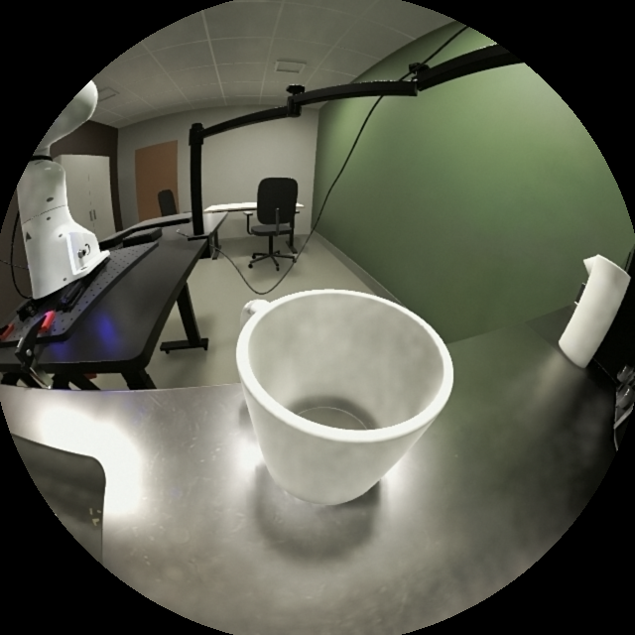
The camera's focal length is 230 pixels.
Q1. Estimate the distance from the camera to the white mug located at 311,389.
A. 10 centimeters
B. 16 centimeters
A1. B

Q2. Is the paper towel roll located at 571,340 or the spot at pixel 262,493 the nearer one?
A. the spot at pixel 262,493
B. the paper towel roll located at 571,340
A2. A

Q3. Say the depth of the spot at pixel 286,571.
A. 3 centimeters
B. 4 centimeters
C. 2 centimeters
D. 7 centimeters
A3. D

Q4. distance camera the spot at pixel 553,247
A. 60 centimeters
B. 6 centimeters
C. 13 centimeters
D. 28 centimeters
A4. A

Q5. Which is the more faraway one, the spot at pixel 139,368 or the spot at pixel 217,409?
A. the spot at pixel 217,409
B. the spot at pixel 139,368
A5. B

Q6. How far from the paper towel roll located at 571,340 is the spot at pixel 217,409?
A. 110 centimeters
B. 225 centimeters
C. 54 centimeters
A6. C

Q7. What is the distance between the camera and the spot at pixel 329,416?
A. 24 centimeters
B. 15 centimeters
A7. B

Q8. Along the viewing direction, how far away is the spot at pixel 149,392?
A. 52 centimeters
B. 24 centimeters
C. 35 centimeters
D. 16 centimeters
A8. D

